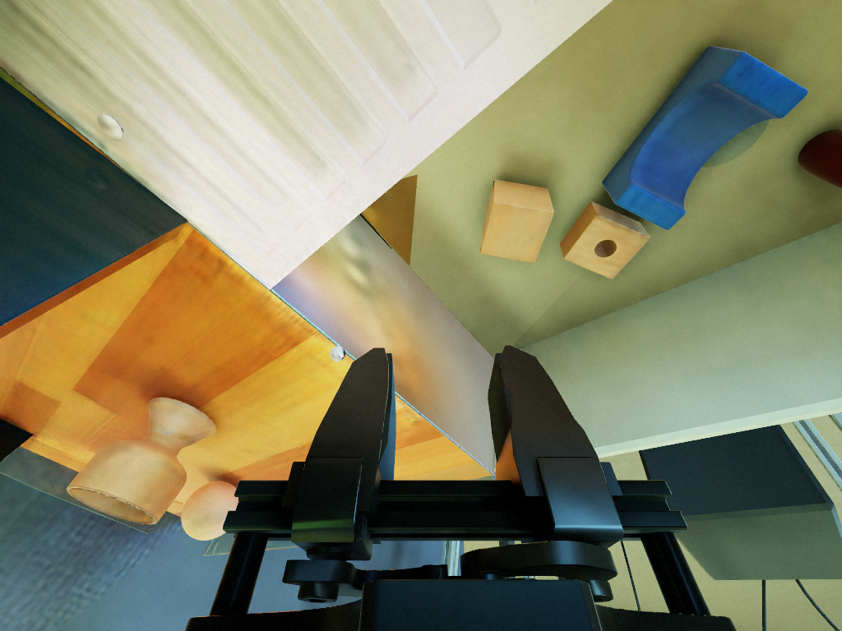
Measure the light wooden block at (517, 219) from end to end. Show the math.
Physical size ≈ 4.0 cm
Edge pixels: (511, 258), (524, 184)
Size in the image = √((524 - 511)² + (258 - 184)²) = 75 px
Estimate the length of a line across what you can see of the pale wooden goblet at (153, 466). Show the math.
Physical size ≈ 4.3 cm
Edge pixels: (119, 440), (182, 488)
Size in the image = √((182 - 119)² + (488 - 440)²) = 79 px
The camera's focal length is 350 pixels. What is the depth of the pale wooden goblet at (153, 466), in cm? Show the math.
Depth = focal length × physical size / size in the image = 350 × 4.3 / 79 = 19.1 cm
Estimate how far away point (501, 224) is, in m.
0.169
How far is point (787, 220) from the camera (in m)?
0.174
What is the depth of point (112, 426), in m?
0.259
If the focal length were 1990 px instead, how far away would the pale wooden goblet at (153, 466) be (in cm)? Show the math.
Depth = focal length × physical size / size in the image = 1990 × 4.3 / 79 = 108.3 cm
